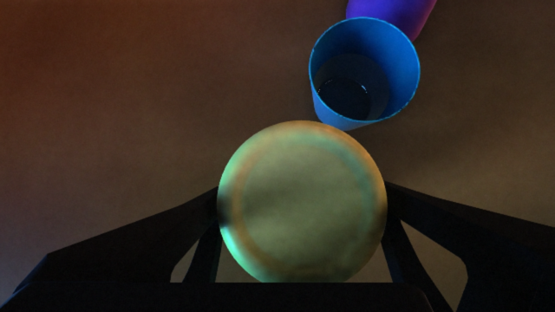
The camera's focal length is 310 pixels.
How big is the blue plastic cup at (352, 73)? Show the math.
Actual size ≈ 8.4 cm
Edge pixels: (311, 86), (416, 53)
Size in pixels = sqrt((416 - 311)^2 + (86 - 53)^2) = 110 px
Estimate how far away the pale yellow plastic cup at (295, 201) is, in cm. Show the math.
Actual size ≈ 5.4 cm
Edge pixels: (216, 201), (387, 201)
Size in pixels = 387 - 216 = 171 px
Distance from the camera = focal length * actual size / size in pixels = 310 * 5.4 / 171 = 9.8 cm
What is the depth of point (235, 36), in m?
0.32
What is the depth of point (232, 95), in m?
0.31
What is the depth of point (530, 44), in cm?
31.0
